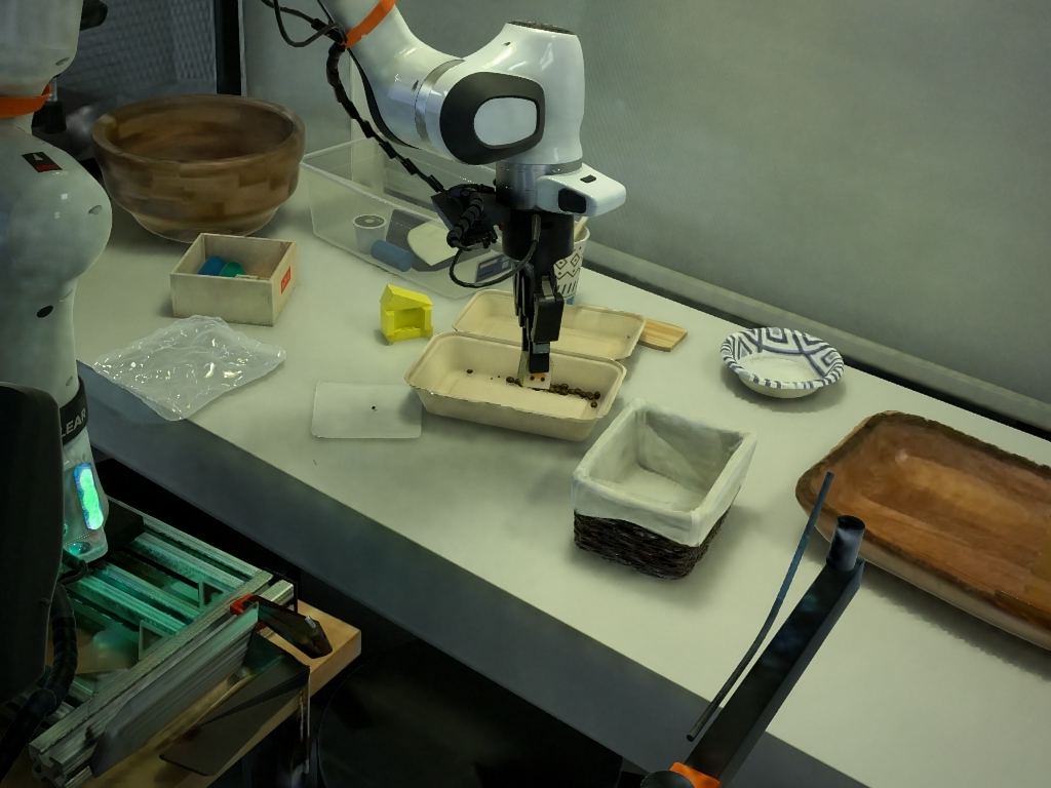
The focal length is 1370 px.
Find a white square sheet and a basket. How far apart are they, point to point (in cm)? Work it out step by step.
White square sheet: pixel (399, 410), depth: about 160.5 cm
Basket: pixel (635, 490), depth: about 147.7 cm
Difference in the image plane: about 27.9 cm
Depth difference = 160.5 - 147.7 = 12.8 cm
Straight-line distance = sqrt(difference in the image plane^2 + depth difference^2) = sqrt(27.9^2 + 12.8^2) = 30.7 cm
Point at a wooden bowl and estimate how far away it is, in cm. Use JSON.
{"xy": [234, 152], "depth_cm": 210.4}
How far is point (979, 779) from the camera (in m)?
1.149
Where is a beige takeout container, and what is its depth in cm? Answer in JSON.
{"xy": [600, 330], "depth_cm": 179.8}
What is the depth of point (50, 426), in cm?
101.6
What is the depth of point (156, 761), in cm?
110.9
